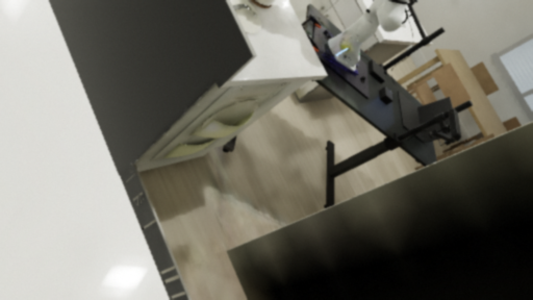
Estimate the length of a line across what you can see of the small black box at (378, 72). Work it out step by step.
Real span ≈ 14.0 cm
Edges: (368, 64), (385, 79)
Span in pixels = √((385 − 368)² + (79 − 64)²) = 23 px
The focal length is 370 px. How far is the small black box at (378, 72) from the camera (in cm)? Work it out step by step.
Depth = focal length × real span ÷ span in pixels = 370 × 14.0 ÷ 23 = 225.2 cm
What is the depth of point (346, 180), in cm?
317.3
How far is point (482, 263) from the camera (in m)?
0.832
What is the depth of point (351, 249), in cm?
105.4
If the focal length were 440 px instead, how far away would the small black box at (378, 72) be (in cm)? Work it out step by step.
Depth = focal length × real span ÷ span in pixels = 440 × 14.0 ÷ 23 = 267.8 cm
